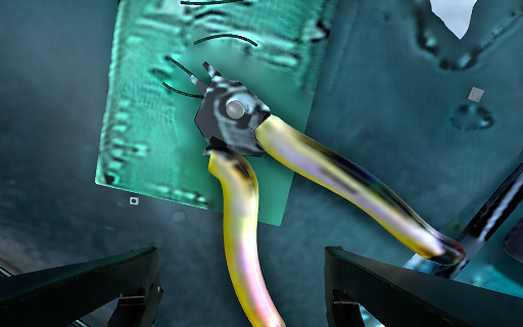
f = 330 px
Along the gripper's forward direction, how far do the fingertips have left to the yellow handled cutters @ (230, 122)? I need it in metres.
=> That'd be 0.030 metres.
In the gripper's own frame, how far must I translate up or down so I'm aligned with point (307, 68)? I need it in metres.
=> You'd move 0.060 metres up.
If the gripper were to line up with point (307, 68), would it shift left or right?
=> right
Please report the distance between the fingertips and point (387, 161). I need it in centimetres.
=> Approximately 7.4 centimetres.
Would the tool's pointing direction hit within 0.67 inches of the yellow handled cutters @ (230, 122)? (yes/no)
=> No
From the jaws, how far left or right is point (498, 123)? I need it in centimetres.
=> Close to 10.1 centimetres to the right.
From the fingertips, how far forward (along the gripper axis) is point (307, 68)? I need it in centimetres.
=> 3.8 centimetres along the approach axis.
